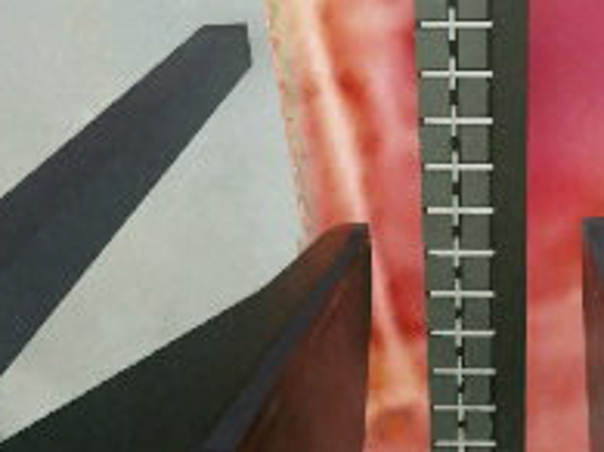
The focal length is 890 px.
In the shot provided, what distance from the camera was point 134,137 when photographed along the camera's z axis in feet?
1.992

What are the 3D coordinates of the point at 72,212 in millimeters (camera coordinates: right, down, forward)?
(-117, -10, 523)

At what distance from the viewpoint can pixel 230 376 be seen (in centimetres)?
9.3

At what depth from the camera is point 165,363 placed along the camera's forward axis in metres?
0.097

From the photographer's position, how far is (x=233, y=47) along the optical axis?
834mm

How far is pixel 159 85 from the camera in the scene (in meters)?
0.711

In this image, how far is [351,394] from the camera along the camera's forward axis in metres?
0.123

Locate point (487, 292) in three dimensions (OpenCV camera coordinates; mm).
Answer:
(31, 11, 147)

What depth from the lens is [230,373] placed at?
0.093 m

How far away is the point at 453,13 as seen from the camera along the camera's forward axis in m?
0.128
